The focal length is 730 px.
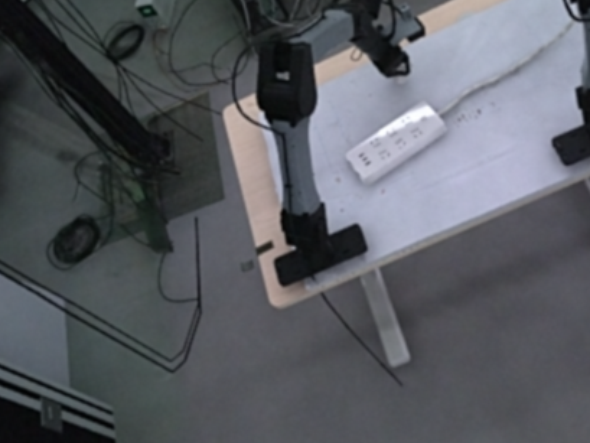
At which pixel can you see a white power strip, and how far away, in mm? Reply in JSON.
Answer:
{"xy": [400, 145], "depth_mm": 1560}

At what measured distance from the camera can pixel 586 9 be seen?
1.134 m

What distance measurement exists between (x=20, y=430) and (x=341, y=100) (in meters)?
1.169

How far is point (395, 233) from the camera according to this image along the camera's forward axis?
1.498 m

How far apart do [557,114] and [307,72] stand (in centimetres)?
57.1

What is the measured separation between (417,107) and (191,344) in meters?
1.169

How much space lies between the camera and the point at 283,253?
1.601 metres

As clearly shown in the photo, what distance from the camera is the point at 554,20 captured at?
62.91 inches

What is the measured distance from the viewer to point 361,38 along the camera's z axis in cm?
146.7

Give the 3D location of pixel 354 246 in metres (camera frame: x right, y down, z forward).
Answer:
(0.122, 0.050, 1.488)

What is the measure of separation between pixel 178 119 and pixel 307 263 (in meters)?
1.535

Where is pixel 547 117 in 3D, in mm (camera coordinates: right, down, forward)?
(527, -217, 1490)

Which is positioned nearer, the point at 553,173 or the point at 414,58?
the point at 553,173

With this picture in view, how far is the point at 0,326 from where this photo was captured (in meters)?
2.356

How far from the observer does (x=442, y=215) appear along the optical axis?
1.476 m

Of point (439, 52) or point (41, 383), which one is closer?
point (439, 52)

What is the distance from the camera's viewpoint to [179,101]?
2912 mm

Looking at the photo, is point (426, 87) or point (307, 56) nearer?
point (307, 56)
